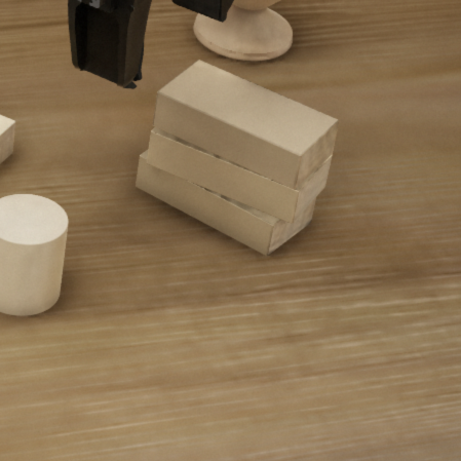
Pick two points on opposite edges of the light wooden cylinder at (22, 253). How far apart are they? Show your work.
Actual size ≈ 4.2 cm
Edge pixels: (15, 316), (29, 194)
Apparent size = √((29 − 15)² + (316 − 194)²) = 123 px
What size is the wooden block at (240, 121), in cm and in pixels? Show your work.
Actual size ≈ 6.4 cm
Edge pixels: (162, 87), (326, 159)
Apparent size = √((326 − 162)² + (159 − 87)²) = 179 px
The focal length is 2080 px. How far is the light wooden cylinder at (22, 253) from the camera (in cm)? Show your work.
Distance = focal length × actual size ÷ apparent size = 2080 × 4.2 ÷ 123 = 71.0 cm
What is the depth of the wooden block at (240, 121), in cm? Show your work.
Distance = focal length × actual size ÷ apparent size = 2080 × 6.4 ÷ 179 = 74.4 cm
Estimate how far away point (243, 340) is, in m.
0.717
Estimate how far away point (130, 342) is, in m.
0.709
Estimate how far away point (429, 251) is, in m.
0.771
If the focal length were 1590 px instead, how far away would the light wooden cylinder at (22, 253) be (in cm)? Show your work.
Distance = focal length × actual size ÷ apparent size = 1590 × 4.2 ÷ 123 = 54.3 cm
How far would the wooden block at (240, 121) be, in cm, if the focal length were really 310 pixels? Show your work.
Distance = focal length × actual size ÷ apparent size = 310 × 6.4 ÷ 179 = 11.1 cm
